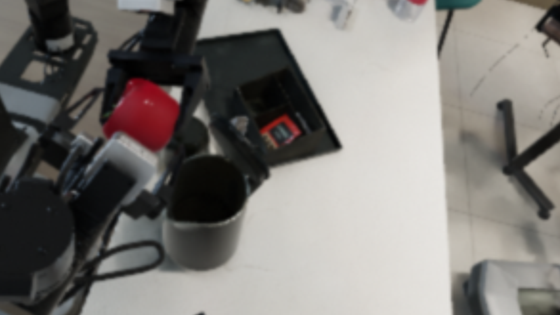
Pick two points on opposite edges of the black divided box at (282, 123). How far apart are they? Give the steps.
True size ≈ 18.3 cm
Edge pixels: (259, 76), (300, 158)
Apparent size = √((300 - 259)² + (158 - 76)²) = 92 px
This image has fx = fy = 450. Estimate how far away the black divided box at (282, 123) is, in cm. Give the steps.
Distance from the camera = focal length × true size / apparent size = 450 × 18.3 / 92 = 89.5 cm
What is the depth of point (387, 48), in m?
1.113
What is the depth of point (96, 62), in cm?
199.6
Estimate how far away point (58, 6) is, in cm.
88.9
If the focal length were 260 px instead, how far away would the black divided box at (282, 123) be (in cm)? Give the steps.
Distance from the camera = focal length × true size / apparent size = 260 × 18.3 / 92 = 51.7 cm
